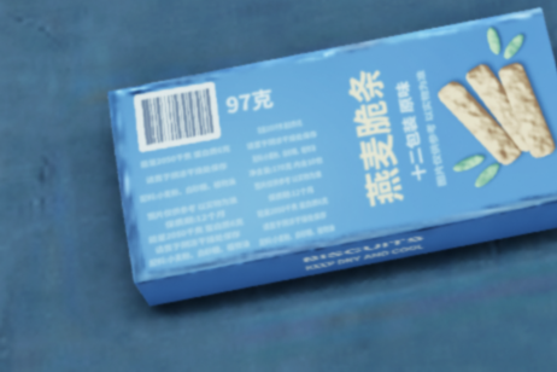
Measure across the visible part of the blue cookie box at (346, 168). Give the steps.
Real size ≈ 10.5 cm
Opposite edges: (323, 49), (365, 264)
Size in the image = √((365 - 323)² + (264 - 49)²) = 219 px
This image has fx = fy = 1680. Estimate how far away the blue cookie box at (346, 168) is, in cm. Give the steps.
Distance = focal length × real size / size in the image = 1680 × 10.5 / 219 = 80.5 cm
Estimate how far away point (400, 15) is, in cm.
85.1
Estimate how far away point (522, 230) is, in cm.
79.8
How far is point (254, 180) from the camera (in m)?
0.782
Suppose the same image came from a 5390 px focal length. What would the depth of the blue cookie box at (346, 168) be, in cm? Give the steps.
Distance = focal length × real size / size in the image = 5390 × 10.5 / 219 = 258.4 cm
